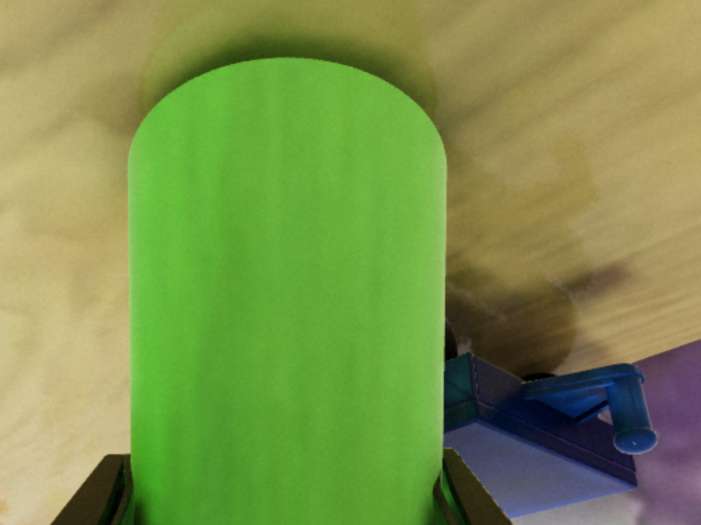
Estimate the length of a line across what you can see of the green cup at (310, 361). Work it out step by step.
True size ≈ 4.8 cm
Endpoints: (129, 361), (443, 361)
Apparent size = 443 − 129 = 314 px
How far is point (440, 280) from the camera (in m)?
0.122
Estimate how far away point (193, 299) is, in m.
0.107
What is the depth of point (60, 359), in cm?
23.2
